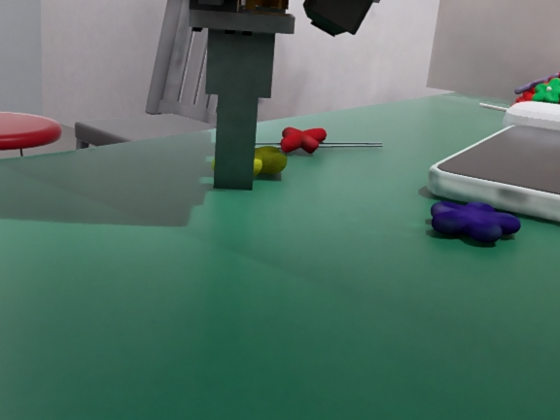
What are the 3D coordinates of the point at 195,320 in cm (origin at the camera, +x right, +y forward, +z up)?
(-2.1, 18.3, -2.8)

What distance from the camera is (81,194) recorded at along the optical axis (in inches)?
10.83

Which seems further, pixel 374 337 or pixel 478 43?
pixel 478 43

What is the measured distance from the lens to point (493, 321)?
0.638 ft

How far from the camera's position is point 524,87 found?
0.531m

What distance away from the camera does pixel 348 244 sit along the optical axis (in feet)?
0.799

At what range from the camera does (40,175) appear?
0.972ft

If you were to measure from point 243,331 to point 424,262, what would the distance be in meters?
0.077

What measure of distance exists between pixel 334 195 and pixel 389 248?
0.060 m

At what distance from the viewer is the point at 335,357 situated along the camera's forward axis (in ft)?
0.558

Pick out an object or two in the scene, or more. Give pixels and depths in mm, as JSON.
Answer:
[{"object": "smartphone", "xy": [510, 174], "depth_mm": 306}, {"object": "purple flower", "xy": [476, 213], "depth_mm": 262}, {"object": "red flower", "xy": [290, 137], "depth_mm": 361}, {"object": "red stool", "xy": [16, 133], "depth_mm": 1628}]

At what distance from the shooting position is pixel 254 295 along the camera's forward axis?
20.0 cm

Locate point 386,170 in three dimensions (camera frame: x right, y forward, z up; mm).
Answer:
(51, 346, 19)

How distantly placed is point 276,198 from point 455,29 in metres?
0.407

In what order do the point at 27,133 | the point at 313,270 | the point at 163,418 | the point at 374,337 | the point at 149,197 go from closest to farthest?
1. the point at 163,418
2. the point at 374,337
3. the point at 313,270
4. the point at 149,197
5. the point at 27,133

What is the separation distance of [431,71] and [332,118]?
0.217 metres

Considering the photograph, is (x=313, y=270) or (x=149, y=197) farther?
(x=149, y=197)

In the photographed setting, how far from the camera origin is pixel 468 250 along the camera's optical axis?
247 millimetres
